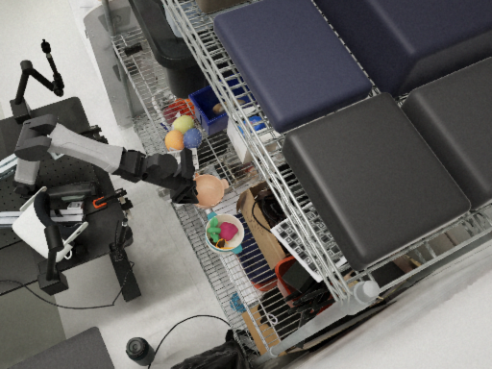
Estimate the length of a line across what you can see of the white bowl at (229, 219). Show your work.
Actual span ≈ 13.3 cm
Edge pixels: (222, 254), (226, 214)
Span in pixels = sqrt((226 - 222)^2 + (254 - 214)^2) = 40 px
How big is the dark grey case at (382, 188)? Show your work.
Actual span ≈ 21.8 cm
Edge pixels: (335, 111), (414, 241)
Span in pixels = sqrt((414 - 335)^2 + (241 - 111)^2) = 152 px
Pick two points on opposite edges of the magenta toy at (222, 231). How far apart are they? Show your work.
Actual span ≈ 8.3 cm
Edge pixels: (209, 227), (233, 236)
Span in pixels = sqrt((233 - 209)^2 + (236 - 227)^2) = 26 px
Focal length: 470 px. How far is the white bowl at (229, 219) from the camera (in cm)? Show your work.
Depth = focal length * actual span / span in pixels = 470 * 13.3 / 40 = 156.3 cm
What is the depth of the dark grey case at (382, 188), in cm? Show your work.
Depth = focal length * actual span / span in pixels = 470 * 21.8 / 152 = 67.4 cm
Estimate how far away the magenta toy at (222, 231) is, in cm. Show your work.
Depth = focal length * actual span / span in pixels = 470 * 8.3 / 26 = 150.0 cm
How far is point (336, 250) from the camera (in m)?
1.23
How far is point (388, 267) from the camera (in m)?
1.25
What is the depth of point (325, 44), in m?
0.77
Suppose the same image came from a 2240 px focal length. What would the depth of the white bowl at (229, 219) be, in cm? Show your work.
Depth = focal length * actual span / span in pixels = 2240 * 13.3 / 40 = 744.8 cm
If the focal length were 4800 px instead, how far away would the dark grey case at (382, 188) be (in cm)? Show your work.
Depth = focal length * actual span / span in pixels = 4800 * 21.8 / 152 = 688.4 cm
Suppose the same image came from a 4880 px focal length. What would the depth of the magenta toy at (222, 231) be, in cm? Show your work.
Depth = focal length * actual span / span in pixels = 4880 * 8.3 / 26 = 1557.8 cm
